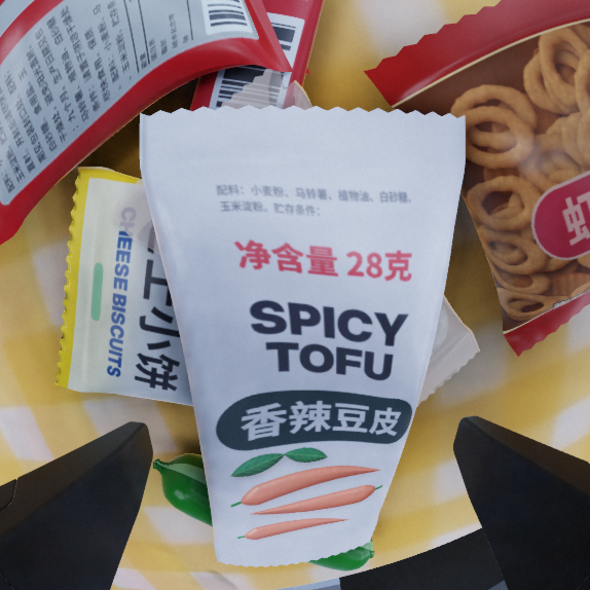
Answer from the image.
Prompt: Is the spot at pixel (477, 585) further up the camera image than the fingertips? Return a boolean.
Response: False.

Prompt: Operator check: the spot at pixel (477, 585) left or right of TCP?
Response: Should be right.

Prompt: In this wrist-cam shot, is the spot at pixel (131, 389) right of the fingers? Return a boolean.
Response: false

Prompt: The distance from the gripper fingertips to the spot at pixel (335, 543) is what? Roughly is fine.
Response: Approximately 5 cm.

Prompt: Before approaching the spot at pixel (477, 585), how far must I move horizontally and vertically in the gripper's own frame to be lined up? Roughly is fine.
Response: Move 13 cm to the right and 19 cm down.

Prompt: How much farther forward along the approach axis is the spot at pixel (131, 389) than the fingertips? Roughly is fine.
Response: 1 cm.

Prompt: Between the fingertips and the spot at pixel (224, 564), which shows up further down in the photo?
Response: The spot at pixel (224, 564) is further down in the photo.

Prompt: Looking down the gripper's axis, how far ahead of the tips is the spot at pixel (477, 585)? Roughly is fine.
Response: 4 cm or so.

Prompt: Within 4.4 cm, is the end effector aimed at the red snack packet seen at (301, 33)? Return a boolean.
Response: false

